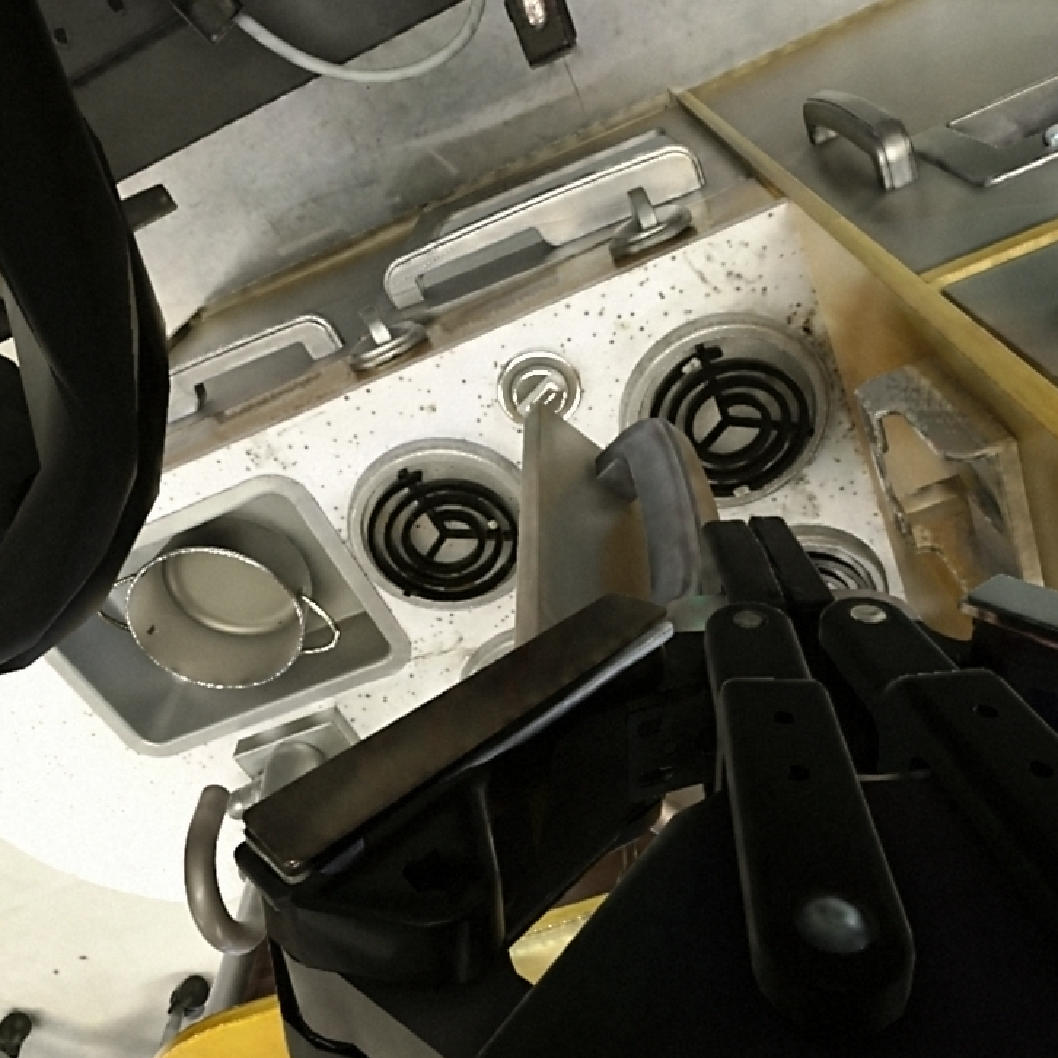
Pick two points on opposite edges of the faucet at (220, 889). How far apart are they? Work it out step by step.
Physical size ≈ 9.4 cm
Opposite edges: (196, 805), (239, 954)
Apparent size = √((239 − 196)² + (954 − 805)²) = 155 px
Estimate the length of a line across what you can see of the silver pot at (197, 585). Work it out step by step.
Physical size ≈ 13.5 cm
Opposite edges: (143, 649), (305, 564)
Apparent size = √((305 − 143)² + (649 − 564)²) = 183 px
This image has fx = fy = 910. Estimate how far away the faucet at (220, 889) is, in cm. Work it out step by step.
Distance = focal length × physical size ÷ apparent size = 910 × 9.4 ÷ 155 = 55.2 cm
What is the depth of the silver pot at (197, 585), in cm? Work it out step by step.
Distance = focal length × physical size ÷ apparent size = 910 × 13.5 ÷ 183 = 67.1 cm
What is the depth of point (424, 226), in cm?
93.6
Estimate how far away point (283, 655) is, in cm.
71.3
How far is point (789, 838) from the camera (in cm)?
7.9
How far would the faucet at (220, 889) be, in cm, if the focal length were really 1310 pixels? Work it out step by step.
Distance = focal length × physical size ÷ apparent size = 1310 × 9.4 ÷ 155 = 79.4 cm
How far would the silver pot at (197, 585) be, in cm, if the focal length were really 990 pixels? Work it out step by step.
Distance = focal length × physical size ÷ apparent size = 990 × 13.5 ÷ 183 = 73.0 cm
